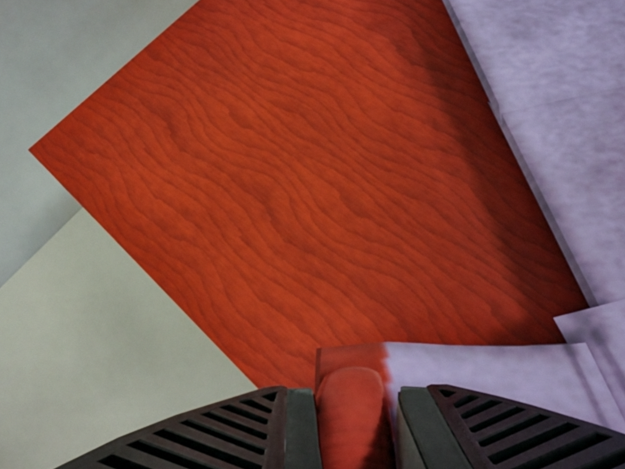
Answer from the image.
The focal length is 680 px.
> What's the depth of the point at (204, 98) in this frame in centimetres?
~27.1 cm.
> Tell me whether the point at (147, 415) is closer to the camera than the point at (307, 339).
Nope.
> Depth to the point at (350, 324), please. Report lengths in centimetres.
~20.2 cm.
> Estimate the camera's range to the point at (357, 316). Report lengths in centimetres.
~20.3 cm.
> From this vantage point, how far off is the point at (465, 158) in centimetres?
~22.0 cm.
